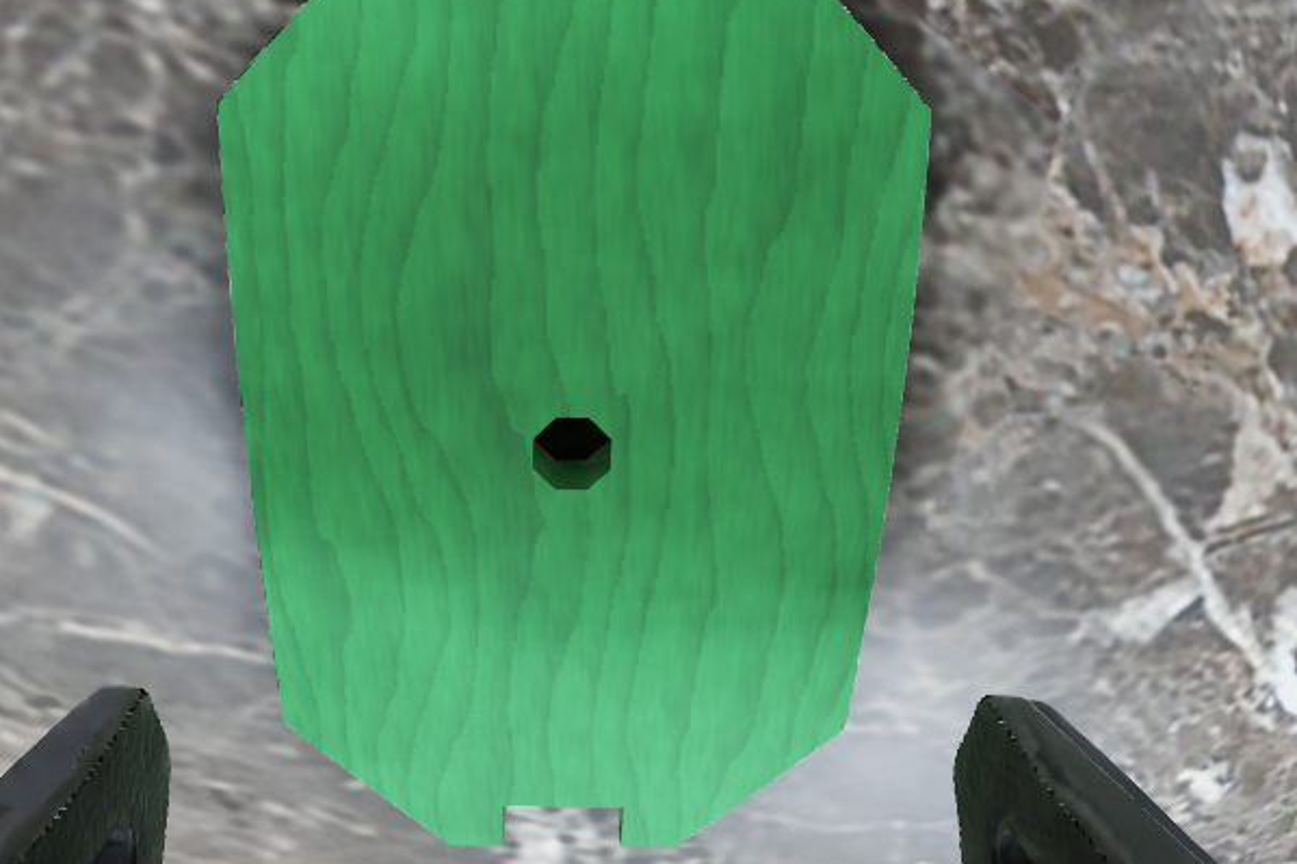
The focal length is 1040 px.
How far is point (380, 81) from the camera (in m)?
0.093
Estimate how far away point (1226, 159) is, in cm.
9.9
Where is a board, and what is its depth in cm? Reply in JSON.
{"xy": [386, 217], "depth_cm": 9.8}
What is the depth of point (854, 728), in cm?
13.2
